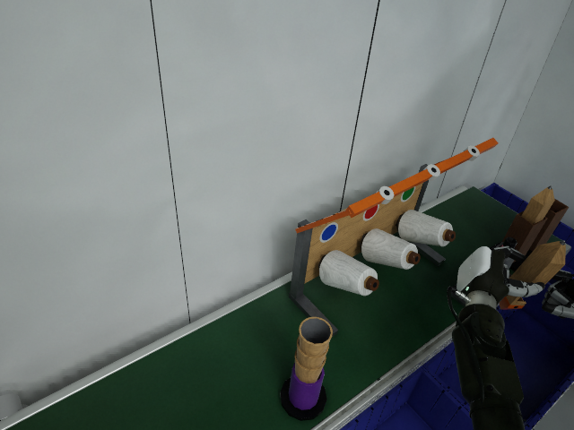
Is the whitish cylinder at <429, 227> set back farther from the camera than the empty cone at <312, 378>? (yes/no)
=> Yes.
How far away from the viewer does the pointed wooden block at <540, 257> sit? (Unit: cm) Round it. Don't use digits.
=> Eighty-one centimetres.
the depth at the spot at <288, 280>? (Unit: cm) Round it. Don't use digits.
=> One hundred two centimetres.
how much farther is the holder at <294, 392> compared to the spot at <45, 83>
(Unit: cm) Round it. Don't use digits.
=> Eighteen centimetres.
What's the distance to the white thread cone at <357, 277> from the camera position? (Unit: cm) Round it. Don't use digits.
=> Eighty-four centimetres.
